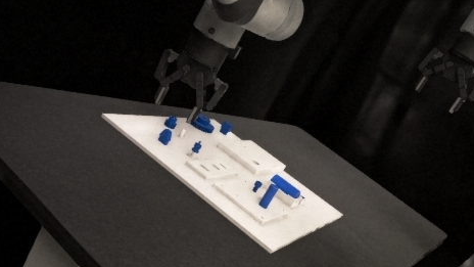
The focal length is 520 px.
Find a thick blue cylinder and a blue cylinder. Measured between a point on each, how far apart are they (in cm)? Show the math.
Thick blue cylinder: pixel (293, 193), depth ≈ 97.9 cm
Blue cylinder: pixel (264, 203), depth ≈ 88.3 cm
Gap across the image ≈ 5.9 cm
Depth gap = 97.9 - 88.3 = 9.6 cm
Distance = √(gap across the image² + depth gap²) = √(5.9² + 9.6²) = 11.3 cm
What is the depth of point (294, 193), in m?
0.979
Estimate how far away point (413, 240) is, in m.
1.262
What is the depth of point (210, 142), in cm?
107.3
